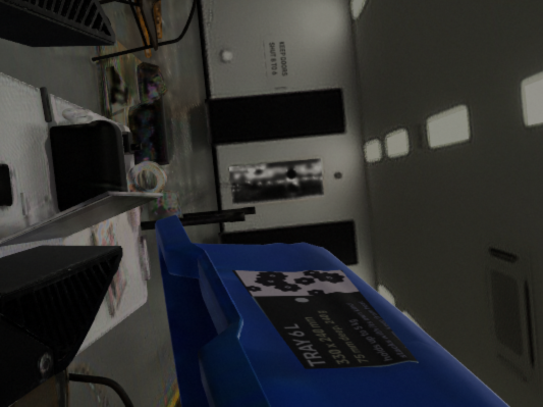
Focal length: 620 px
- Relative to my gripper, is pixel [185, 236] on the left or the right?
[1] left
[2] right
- [2] right
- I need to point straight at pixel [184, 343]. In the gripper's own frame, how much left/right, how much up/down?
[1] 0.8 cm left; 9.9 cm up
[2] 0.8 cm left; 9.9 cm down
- [2] 0.8 cm left; 9.9 cm down
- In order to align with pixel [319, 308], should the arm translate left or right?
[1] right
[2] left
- [1] right
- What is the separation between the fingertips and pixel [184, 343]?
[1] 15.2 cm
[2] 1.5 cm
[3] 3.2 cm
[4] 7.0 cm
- [1] 15.2 cm
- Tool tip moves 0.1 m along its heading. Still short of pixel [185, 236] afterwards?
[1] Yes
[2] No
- [2] No
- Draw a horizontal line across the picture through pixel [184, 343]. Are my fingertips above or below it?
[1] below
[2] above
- [2] above
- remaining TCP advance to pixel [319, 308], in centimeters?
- 2.1 cm.
